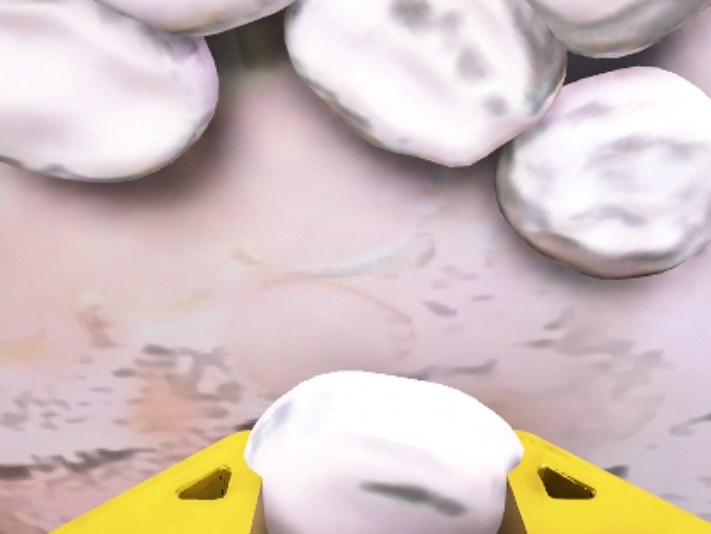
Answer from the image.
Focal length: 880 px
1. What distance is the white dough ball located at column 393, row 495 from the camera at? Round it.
approximately 10 cm
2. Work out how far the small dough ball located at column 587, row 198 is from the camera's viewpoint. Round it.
approximately 11 cm
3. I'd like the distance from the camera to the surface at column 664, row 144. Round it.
approximately 11 cm
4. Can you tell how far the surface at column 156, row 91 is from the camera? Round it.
approximately 10 cm
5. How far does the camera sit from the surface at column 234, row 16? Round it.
approximately 9 cm
